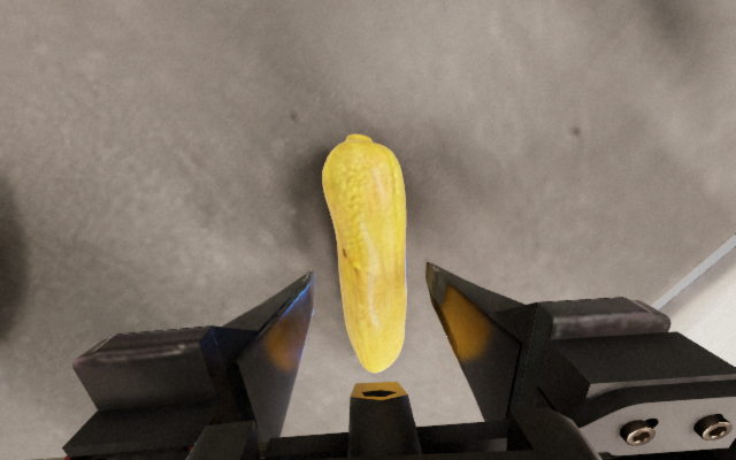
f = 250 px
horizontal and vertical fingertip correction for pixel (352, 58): Left by 0.8 centimeters, then up by 11.1 centimeters.
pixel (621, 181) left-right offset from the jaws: Right by 15.4 centimeters.
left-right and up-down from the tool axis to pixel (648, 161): Right by 16.9 centimeters, then up by 5.7 centimeters.
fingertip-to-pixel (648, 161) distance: 18.1 centimeters.
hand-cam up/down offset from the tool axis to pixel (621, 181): Up by 4.5 centimeters.
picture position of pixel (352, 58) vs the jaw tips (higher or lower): Higher.
